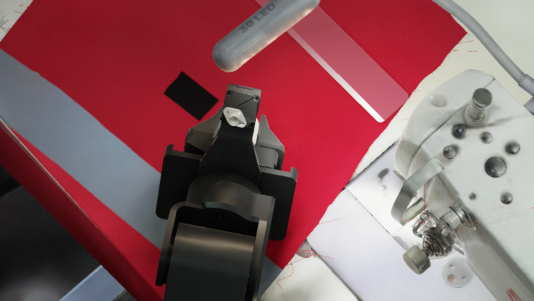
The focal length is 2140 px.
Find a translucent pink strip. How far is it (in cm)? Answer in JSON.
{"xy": [370, 76], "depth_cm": 176.2}
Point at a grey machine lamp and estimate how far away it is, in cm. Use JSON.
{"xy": [256, 28], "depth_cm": 150.5}
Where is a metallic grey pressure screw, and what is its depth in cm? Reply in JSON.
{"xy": [475, 114], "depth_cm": 150.1}
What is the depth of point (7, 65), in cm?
175.6
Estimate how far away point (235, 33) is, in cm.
150.7
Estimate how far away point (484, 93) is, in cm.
148.1
